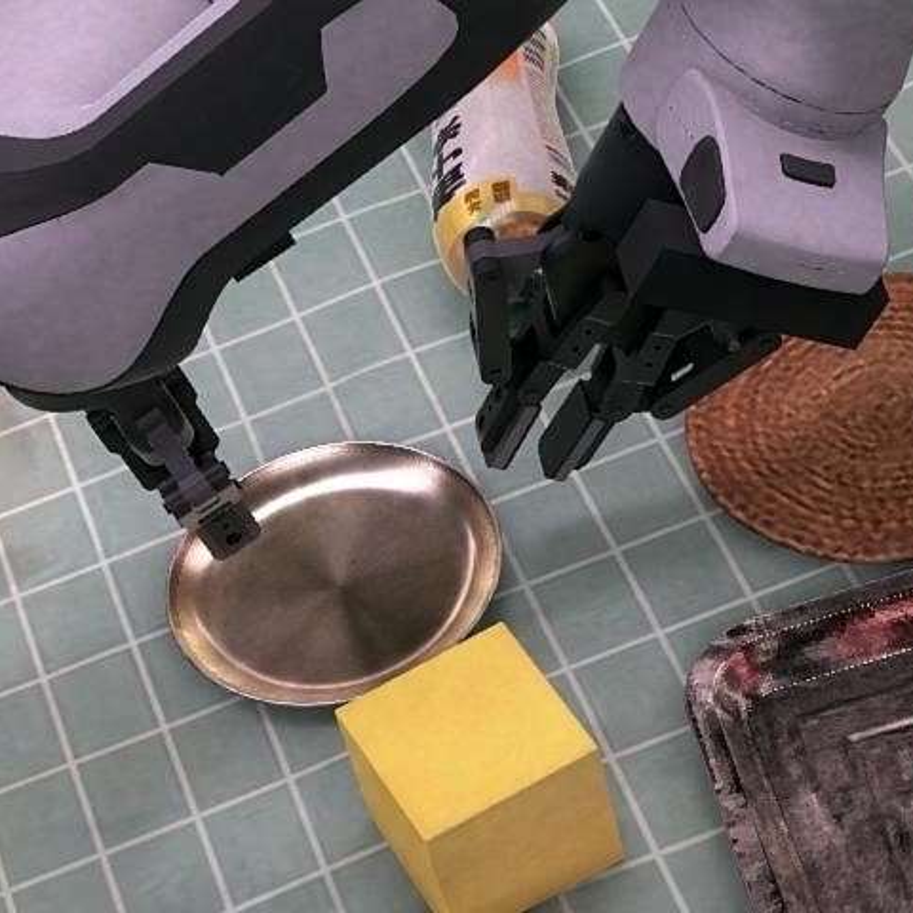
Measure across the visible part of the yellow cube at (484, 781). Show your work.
Actual span: about 9.6 cm
Opposite edges: (421, 663), (546, 897)
Span in pixels = sqrt((546 - 421)^2 + (897 - 663)^2) = 265 px
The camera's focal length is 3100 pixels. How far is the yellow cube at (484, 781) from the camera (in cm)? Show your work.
Depth = focal length * actual span / span in pixels = 3100 * 9.6 / 265 = 112.3 cm
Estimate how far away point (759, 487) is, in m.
1.240
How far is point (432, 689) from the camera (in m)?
1.119
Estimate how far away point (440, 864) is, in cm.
108.8
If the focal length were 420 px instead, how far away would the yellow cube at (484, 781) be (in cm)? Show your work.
Depth = focal length * actual span / span in pixels = 420 * 9.6 / 265 = 15.2 cm
